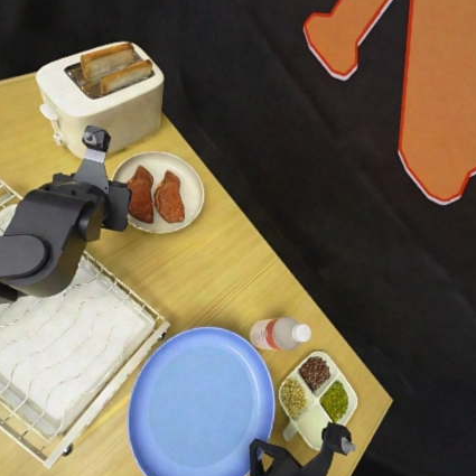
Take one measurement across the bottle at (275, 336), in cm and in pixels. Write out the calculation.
True size ≈ 5.8 cm
Opposite edges: (275, 318), (275, 349)
Size in pixels = 349 - 318 = 31 px
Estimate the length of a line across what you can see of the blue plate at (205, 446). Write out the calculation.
True size ≈ 19.9 cm
Opposite edges: (137, 376), (250, 442)
Size in pixels = √((250 - 137)² + (442 - 376)²) = 131 px
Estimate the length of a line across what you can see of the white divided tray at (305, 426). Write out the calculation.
True size ≈ 20.1 cm
Opposite edges: (282, 434), (342, 374)
Size in pixels = √((342 - 282)² + (434 - 374)²) = 85 px
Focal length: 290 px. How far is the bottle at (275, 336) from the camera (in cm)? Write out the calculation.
Depth = focal length × true size / size in pixels = 290 × 5.8 / 31 = 54.3 cm
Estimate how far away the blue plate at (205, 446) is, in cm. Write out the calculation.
Depth = focal length × true size / size in pixels = 290 × 19.9 / 131 = 44.1 cm
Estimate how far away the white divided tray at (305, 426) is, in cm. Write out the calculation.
Depth = focal length × true size / size in pixels = 290 × 20.1 / 85 = 68.6 cm
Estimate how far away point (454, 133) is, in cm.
39.1
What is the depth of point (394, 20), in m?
0.387
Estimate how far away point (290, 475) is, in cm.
34.0
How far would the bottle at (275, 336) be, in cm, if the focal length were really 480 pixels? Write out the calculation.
Depth = focal length × true size / size in pixels = 480 × 5.8 / 31 = 89.8 cm
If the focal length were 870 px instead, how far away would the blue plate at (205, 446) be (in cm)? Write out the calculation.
Depth = focal length × true size / size in pixels = 870 × 19.9 / 131 = 132.2 cm
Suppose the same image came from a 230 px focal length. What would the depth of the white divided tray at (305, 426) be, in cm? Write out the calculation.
Depth = focal length × true size / size in pixels = 230 × 20.1 / 85 = 54.4 cm
